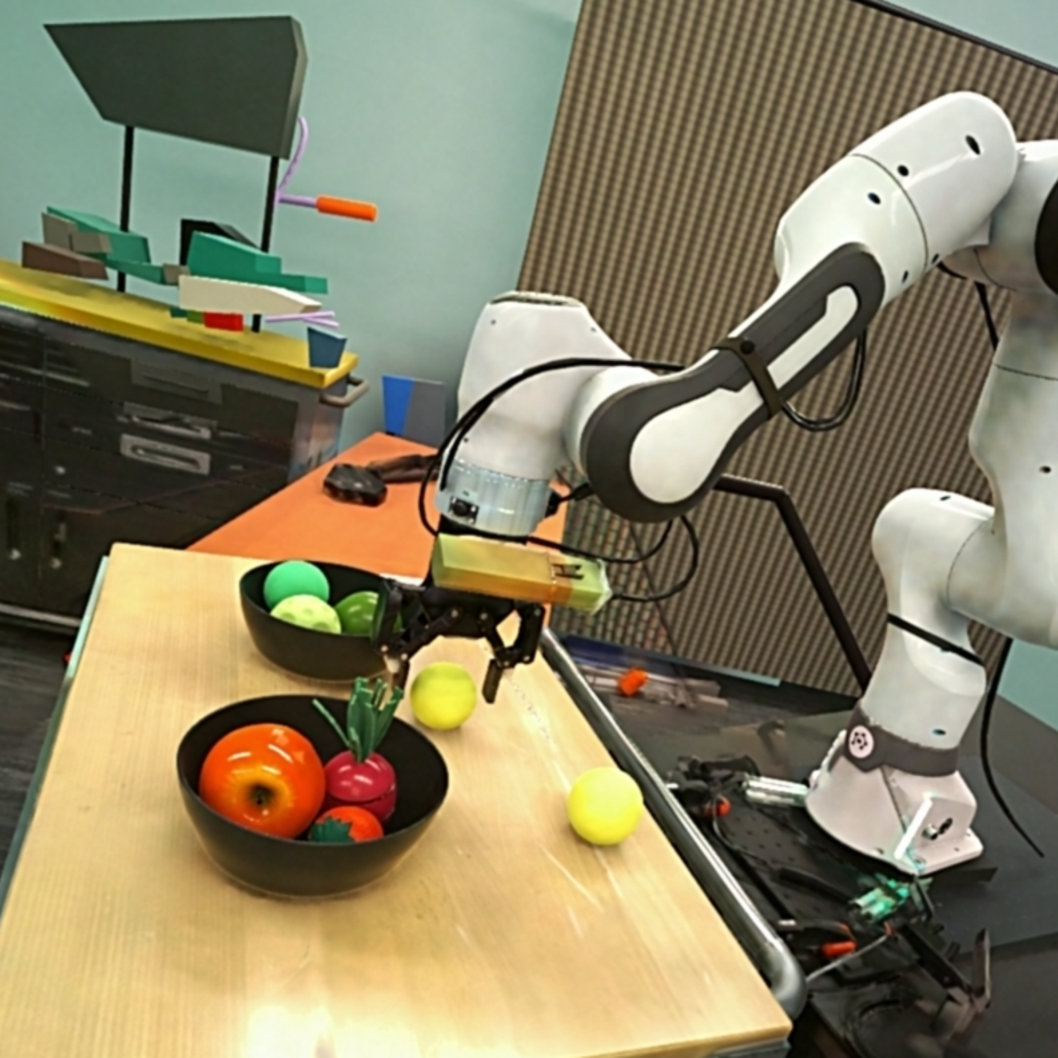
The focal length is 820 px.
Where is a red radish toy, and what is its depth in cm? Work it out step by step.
Location: (368, 771)
Endpoints: (351, 801), (359, 677)
Apparent size = sqrt((359 - 351)^2 + (801 - 677)^2) = 124 px
Physical size ≈ 8.3 cm
Distance from the camera = focal length * physical size / apparent size = 820 * 8.3 / 124 = 54.9 cm
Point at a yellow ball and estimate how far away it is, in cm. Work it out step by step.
Location: (591, 807)
Endpoints: (605, 768), (605, 843)
Apparent size = 843 - 768 = 75 px
Physical size ≈ 5.7 cm
Distance from the camera = focal length * physical size / apparent size = 820 * 5.7 / 75 = 62.3 cm
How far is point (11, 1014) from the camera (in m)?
0.396
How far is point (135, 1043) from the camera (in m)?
0.399
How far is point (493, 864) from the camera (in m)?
0.591
